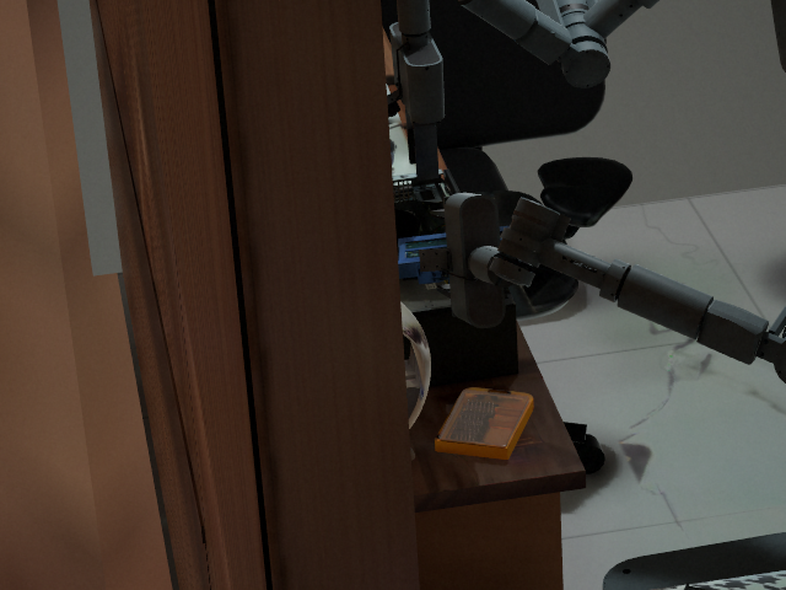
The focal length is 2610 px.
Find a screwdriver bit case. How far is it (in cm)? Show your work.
Pixel: (490, 429)
Edge pixels: (446, 418), (524, 427)
Span in the image = sqrt((524 - 446)**2 + (427 - 418)**2) = 79 px
Actual span ~ 9.7 cm
Depth = focal length * actual span / span in the image = 2610 * 9.7 / 79 = 320.5 cm
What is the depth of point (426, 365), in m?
3.103
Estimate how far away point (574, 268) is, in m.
2.962
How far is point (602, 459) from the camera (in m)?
4.642
